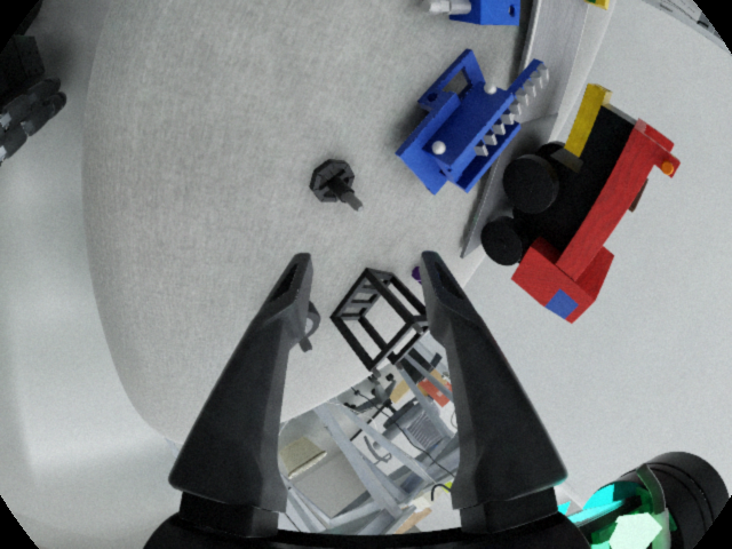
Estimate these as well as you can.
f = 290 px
What is the depth value of the lorry seen at x=538, y=198? (Unit: m)
0.189 m
How far is the lorry seen at x=538, y=198 located from the surface at x=321, y=182? (Unit: m)
0.161 m
I'm trying to figure out if the surface at x=341, y=267 or the steering wheel seen at x=342, y=189 is closer to the camera. Which?
The steering wheel seen at x=342, y=189
